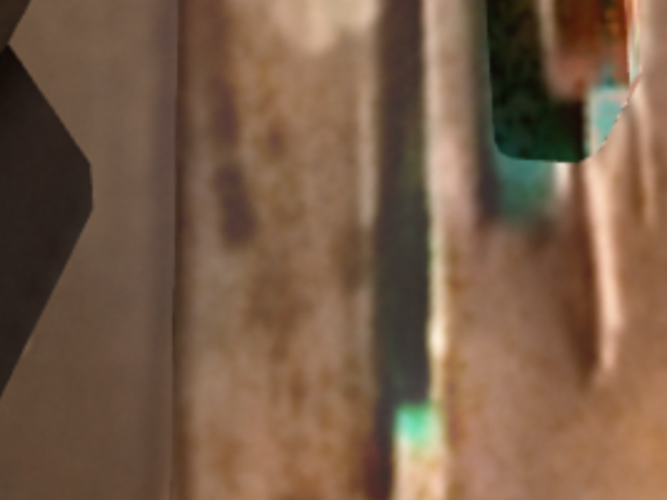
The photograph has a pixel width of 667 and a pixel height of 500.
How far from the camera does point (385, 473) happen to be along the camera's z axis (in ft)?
0.67

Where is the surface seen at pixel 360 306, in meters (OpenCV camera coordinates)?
(0.003, 0.006, 0.204)

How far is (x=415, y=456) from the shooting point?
0.20 meters

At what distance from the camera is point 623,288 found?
7.97 inches

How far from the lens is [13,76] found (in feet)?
0.35

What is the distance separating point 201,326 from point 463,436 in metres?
0.03

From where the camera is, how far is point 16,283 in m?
0.10

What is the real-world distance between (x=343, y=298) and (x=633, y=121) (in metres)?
0.04

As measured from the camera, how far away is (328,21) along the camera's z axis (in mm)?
207

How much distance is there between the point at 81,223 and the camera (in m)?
0.11

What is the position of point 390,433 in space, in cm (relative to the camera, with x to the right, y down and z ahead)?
(0.7, 2.1, 20.3)

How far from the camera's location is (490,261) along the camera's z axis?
204 millimetres

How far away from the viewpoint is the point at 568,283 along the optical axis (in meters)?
0.20

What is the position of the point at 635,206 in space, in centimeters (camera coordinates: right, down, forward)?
(3.4, -0.5, 20.3)
